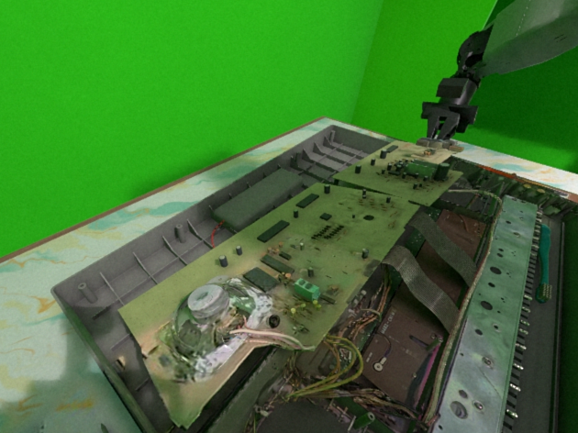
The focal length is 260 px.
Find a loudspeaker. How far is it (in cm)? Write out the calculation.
Location: (220, 311)
Edges: (200, 372), (271, 300)
Size in the image = √((271 − 200)² + (372 − 300)²) = 101 px
Physical size ≈ 9.7 cm
Depth = focal length × physical size ÷ size in the image = 260 × 9.7 ÷ 101 = 25.0 cm
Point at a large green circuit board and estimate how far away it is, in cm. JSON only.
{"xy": [321, 260], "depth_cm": 31.4}
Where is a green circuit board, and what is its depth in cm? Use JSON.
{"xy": [430, 179], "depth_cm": 43.2}
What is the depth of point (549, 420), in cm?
24.8
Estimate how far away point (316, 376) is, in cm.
28.0
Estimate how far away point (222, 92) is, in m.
0.733
